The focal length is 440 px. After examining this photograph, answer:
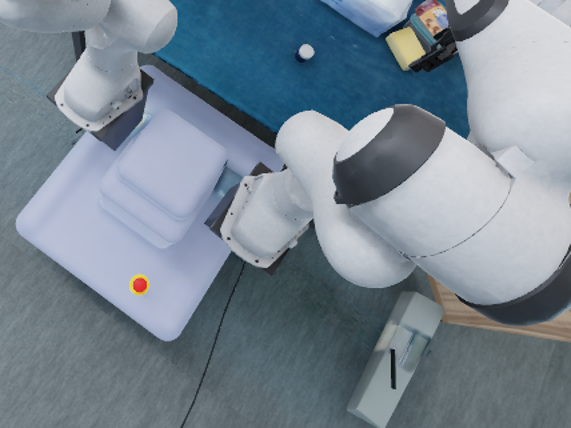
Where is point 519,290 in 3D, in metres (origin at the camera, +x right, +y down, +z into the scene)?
(0.172, 0.054, 0.423)

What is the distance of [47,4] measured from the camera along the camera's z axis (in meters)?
0.42

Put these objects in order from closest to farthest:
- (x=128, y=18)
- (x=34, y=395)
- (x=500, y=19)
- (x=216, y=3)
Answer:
(x=500, y=19) < (x=128, y=18) < (x=216, y=3) < (x=34, y=395)

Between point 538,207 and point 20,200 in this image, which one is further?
point 20,200

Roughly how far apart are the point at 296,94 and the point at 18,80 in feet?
4.00

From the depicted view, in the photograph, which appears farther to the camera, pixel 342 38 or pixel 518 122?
pixel 342 38

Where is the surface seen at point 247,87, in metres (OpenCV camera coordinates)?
(-0.100, -0.326, 1.115)

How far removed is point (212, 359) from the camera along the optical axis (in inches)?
68.38

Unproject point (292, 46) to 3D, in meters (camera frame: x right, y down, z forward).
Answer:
(0.017, -0.455, 1.181)

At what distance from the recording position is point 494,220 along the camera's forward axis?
40.2 centimetres

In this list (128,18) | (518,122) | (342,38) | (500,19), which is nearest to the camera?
(518,122)

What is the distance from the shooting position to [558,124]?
39.7 cm

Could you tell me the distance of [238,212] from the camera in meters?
1.03

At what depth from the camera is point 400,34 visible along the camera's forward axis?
127.2 cm

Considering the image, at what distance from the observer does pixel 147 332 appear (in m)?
1.65

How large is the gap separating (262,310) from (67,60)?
1.32 meters

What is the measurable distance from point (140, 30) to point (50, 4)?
226mm

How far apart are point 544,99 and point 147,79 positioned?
2.705ft

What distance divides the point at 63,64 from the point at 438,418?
6.728 feet

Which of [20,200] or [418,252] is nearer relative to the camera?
[418,252]

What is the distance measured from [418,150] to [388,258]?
0.14 metres

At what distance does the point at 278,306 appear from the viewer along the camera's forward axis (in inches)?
73.27

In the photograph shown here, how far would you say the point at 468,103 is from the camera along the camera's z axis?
0.48 meters
